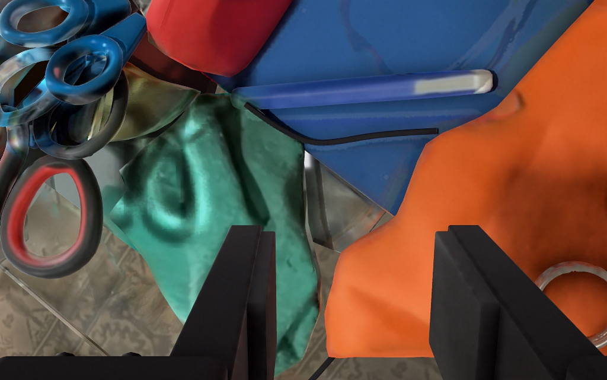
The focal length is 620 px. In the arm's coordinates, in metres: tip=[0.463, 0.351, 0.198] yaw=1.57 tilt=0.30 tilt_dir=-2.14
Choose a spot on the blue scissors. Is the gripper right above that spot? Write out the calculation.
Blue scissors: pixel (115, 46)
Going straight down, the gripper lands at: (416, 197)
Offset right in the image: about -0.119 m
Offset up in the image: about 0.068 m
Image right, in the arm's axes = (cos(yaw), sin(yaw)) = (cos(1.57), sin(1.57)) = (0.001, 1.000)
Image up, in the arm's axes = (-sin(yaw), cos(yaw)) = (-1.000, 0.001)
Move = offset right * image right + offset up * image up = -0.119 * (0.001, 1.000) + 0.068 * (-1.000, 0.001) = (-0.068, -0.119) m
New position = tip + move = (0.463, 0.351) + (-0.068, -0.119) = (0.395, 0.232) m
Length of the move = sqrt((-0.068)^2 + (-0.119)^2) = 0.137 m
Lined up (within 0.02 m)? 0.137 >= 0.02, so no
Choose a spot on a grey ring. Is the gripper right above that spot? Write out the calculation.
Grey ring: pixel (590, 270)
Going straight down, the gripper lands at: (416, 197)
Offset right in the image: about 0.071 m
Offset up in the image: about -0.022 m
Image right, in the arm's axes = (cos(yaw), sin(yaw)) = (cos(1.57), sin(1.57)) = (0.001, 1.000)
Image up, in the arm's axes = (-sin(yaw), cos(yaw)) = (-1.000, 0.001)
Move = offset right * image right + offset up * image up = 0.071 * (0.001, 1.000) + (-0.022) * (-1.000, 0.001) = (0.022, 0.071) m
New position = tip + move = (0.463, 0.351) + (0.022, 0.071) = (0.485, 0.422) m
Length of the move = sqrt(0.022^2 + 0.071^2) = 0.074 m
Lined up (within 0.02 m)? 0.074 >= 0.02, so no
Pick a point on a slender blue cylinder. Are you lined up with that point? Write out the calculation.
Slender blue cylinder: pixel (402, 86)
Going straight down, the gripper lands at: (416, 197)
Offset right in the image: about -0.010 m
Offset up in the image: about 0.054 m
Image right, in the arm's axes = (cos(yaw), sin(yaw)) = (cos(1.57), sin(1.57)) = (0.001, 1.000)
Image up, in the arm's axes = (-sin(yaw), cos(yaw)) = (-1.000, 0.001)
Move = offset right * image right + offset up * image up = -0.010 * (0.001, 1.000) + 0.054 * (-1.000, 0.001) = (-0.054, -0.010) m
New position = tip + move = (0.463, 0.351) + (-0.054, -0.010) = (0.409, 0.341) m
Length of the move = sqrt((-0.054)^2 + (-0.010)^2) = 0.055 m
Lined up (within 0.02 m)? 0.055 >= 0.02, so no
